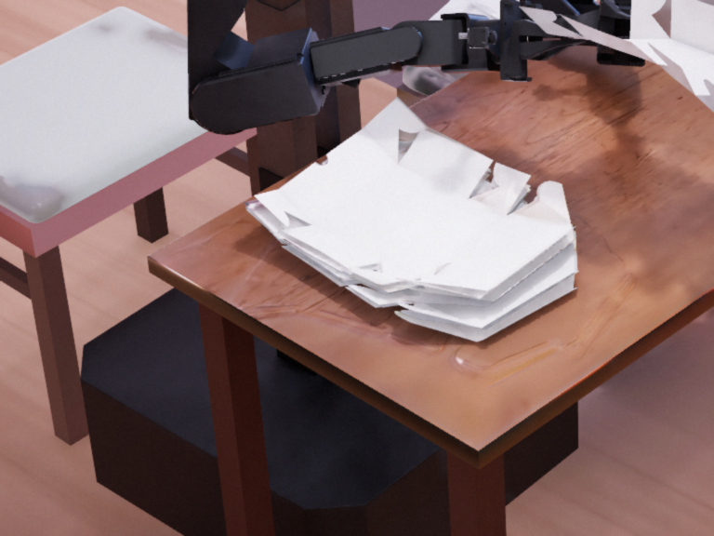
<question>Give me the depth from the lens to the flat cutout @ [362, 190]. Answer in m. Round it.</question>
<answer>3.1 m</answer>
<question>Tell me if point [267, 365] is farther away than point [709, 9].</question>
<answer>yes</answer>
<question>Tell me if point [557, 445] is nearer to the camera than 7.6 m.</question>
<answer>yes</answer>
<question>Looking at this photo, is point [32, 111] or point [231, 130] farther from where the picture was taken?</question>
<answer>point [32, 111]</answer>
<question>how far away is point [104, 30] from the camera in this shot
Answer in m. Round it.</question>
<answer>4.1 m</answer>
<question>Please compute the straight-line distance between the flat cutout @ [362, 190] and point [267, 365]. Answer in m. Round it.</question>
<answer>0.6 m</answer>
